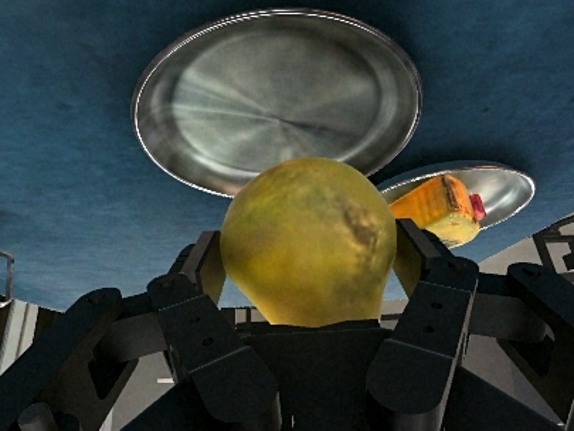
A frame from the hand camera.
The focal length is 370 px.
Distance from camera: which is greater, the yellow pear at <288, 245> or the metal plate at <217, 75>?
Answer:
The metal plate, I'd say.
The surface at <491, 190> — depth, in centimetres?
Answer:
28.1 centimetres or so.
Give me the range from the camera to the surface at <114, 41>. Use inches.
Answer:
5.7 inches or so.
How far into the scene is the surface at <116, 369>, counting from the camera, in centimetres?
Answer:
Its depth is about 10.4 centimetres.
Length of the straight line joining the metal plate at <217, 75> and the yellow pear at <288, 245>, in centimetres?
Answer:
approx 8.6 centimetres
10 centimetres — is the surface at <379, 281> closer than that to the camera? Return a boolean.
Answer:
False
